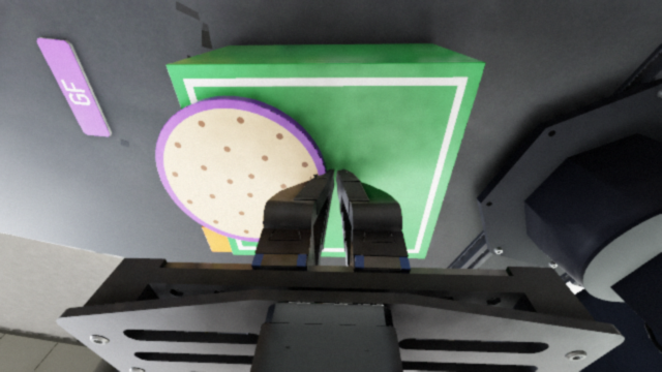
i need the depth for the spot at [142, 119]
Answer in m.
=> 0.243 meters.
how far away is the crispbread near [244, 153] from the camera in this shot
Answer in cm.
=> 15.1 centimeters.
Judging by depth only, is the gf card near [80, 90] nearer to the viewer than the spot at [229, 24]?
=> No.
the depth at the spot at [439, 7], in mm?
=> 185 millimeters.
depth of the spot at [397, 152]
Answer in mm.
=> 155 millimeters.
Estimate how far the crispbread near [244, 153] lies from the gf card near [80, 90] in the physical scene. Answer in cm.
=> 20.0 centimeters.
